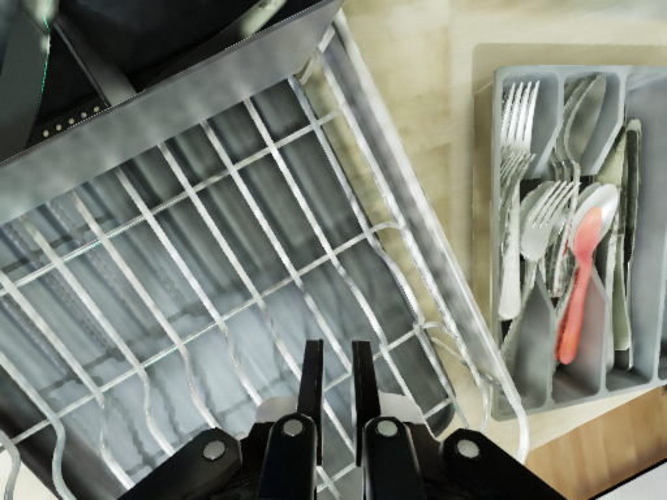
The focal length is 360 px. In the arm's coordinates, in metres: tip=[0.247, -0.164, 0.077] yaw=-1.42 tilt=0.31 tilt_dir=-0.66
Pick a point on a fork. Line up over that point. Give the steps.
Fork: pixel (533, 235)
Where the gripper would land: (290, 275)
Gap right in the picture ≈ 0.220 m
Gap up in the picture ≈ 0.028 m
Picture right, in the arm's axes = (cos(yaw), sin(yaw)) = (cos(-1.42), sin(-1.42)) = (0.150, -0.989)
Picture up, in the arm's axes = (-sin(yaw), cos(yaw)) = (0.989, 0.150)
Move = gap right × picture right + gap up × picture up = 0.220 × (0.150, -0.989) + 0.028 × (0.989, 0.150) = (0.061, -0.213) m
Target = tip + move = (0.247, -0.164) + (0.061, -0.213) = (0.308, -0.377) m
Length of the move = √(0.061² + (-0.213)²) = 0.222 m
Lined up already (within 0.02 m)? 0.222 ≥ 0.02, so no
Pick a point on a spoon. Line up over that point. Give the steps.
Spoon: pixel (575, 145)
Where the gripper would land: (290, 275)
Gap right in the picture ≈ 0.260 m
Gap up in the picture ≈ 0.109 m
Picture right, in the arm's axes = (cos(yaw), sin(yaw)) = (cos(-1.42), sin(-1.42)) = (0.150, -0.989)
Picture up, in the arm's axes = (-sin(yaw), cos(yaw)) = (0.989, 0.150)
Move = gap right × picture right + gap up × picture up = 0.260 × (0.150, -0.989) + 0.109 × (0.989, 0.150) = (0.147, -0.241) m
Target = tip + move = (0.247, -0.164) + (0.147, -0.241) = (0.394, -0.405) m
Length of the move = √(0.147² + (-0.241)²) = 0.282 m
Lined up already (within 0.02 m)? 0.282 ≥ 0.02, so no
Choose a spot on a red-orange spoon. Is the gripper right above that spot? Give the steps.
Red-orange spoon: pixel (592, 232)
Where the gripper would land: (290, 275)
Gap right in the picture ≈ 0.290 m
Gap up in the picture ≈ 0.029 m
Picture right, in the arm's axes = (cos(yaw), sin(yaw)) = (cos(-1.42), sin(-1.42)) = (0.150, -0.989)
Picture up, in the arm's axes = (-sin(yaw), cos(yaw)) = (0.989, 0.150)
Move = gap right × picture right + gap up × picture up = 0.290 × (0.150, -0.989) + 0.029 × (0.989, 0.150) = (0.072, -0.282) m
Target = tip + move = (0.247, -0.164) + (0.072, -0.282) = (0.319, -0.446) m
Length of the move = √(0.072² + (-0.282)²) = 0.291 m
Lined up (within 0.02 m)? 0.291 ≥ 0.02, so no
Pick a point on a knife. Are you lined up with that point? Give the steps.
Knife: pixel (633, 162)
Where the gripper would land: (290, 275)
Gap right in the picture ≈ 0.332 m
Gap up in the picture ≈ 0.096 m
Picture right, in the arm's axes = (cos(yaw), sin(yaw)) = (cos(-1.42), sin(-1.42)) = (0.150, -0.989)
Picture up, in the arm's axes = (-sin(yaw), cos(yaw)) = (0.989, 0.150)
Move = gap right × picture right + gap up × picture up = 0.332 × (0.150, -0.989) + 0.096 × (0.989, 0.150) = (0.145, -0.314) m
Target = tip + move = (0.247, -0.164) + (0.145, -0.314) = (0.392, -0.478) m
Length of the move = √(0.145² + (-0.314)²) = 0.346 m
Lined up (within 0.02 m)? 0.346 ≥ 0.02, so no
